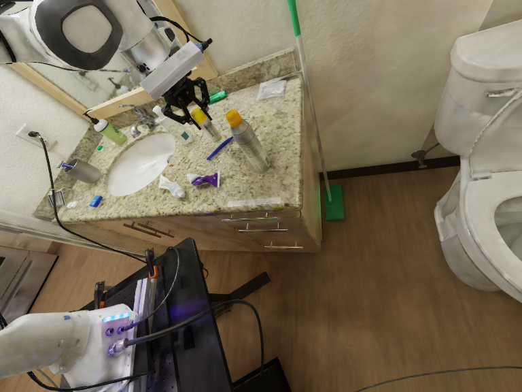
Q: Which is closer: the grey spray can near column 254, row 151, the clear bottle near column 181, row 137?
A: the grey spray can
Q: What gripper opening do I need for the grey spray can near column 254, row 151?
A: 0.050 metres
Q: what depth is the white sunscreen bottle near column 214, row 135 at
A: 0.593 metres
